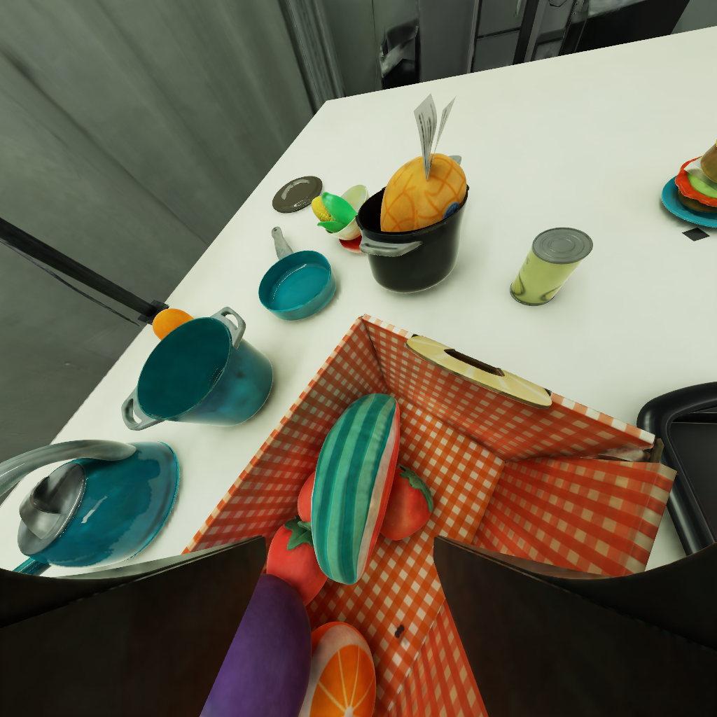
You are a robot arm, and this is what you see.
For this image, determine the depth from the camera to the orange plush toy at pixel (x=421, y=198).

20 centimetres.

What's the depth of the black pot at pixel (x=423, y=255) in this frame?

23 centimetres.

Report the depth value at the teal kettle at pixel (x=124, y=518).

22 centimetres.

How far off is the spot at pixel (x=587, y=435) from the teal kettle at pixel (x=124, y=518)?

39 centimetres.

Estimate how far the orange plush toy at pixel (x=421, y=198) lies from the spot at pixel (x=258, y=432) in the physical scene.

30 centimetres.

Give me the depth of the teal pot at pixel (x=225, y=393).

22 centimetres.

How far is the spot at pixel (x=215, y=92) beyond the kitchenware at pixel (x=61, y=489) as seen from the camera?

62 centimetres.

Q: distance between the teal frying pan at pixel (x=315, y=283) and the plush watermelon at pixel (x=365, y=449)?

27 centimetres.

